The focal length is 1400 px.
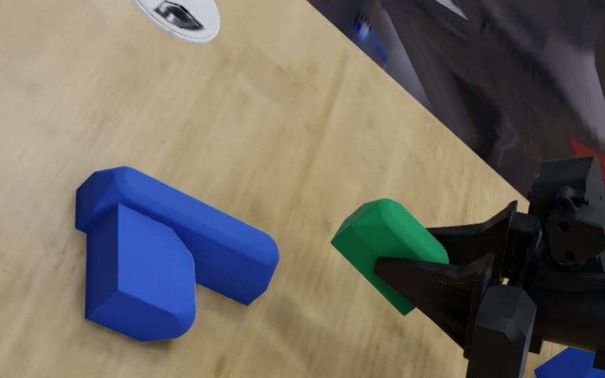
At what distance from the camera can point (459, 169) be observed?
1183 mm

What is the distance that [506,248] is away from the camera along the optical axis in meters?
0.852

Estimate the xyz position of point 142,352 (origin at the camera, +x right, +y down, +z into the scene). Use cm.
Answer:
(-9.0, 9.2, 78.7)

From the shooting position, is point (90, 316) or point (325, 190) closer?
point (90, 316)

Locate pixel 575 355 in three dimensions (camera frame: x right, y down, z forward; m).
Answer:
(0.204, 0.124, 1.045)

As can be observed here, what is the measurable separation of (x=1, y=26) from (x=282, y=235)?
0.232m

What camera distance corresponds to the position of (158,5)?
3.309 ft

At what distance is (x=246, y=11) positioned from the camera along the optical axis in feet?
3.594

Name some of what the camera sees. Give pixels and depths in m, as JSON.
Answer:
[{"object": "white disc", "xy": [209, 14], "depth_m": 1.049}, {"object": "short blue brick", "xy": [125, 253], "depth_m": 0.776}, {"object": "green toy brick", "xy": [382, 225], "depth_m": 0.826}]

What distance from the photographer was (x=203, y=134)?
95.5 centimetres

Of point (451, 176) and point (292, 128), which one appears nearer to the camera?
point (292, 128)

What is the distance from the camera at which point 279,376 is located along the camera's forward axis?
2.811ft

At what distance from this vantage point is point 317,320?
0.919 meters

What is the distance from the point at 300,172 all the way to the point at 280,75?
97 millimetres

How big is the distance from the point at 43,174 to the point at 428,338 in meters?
0.320

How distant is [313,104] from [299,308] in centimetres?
22.1

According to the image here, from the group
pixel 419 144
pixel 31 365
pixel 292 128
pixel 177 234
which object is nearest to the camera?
pixel 31 365

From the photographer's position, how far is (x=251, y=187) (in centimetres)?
95.7
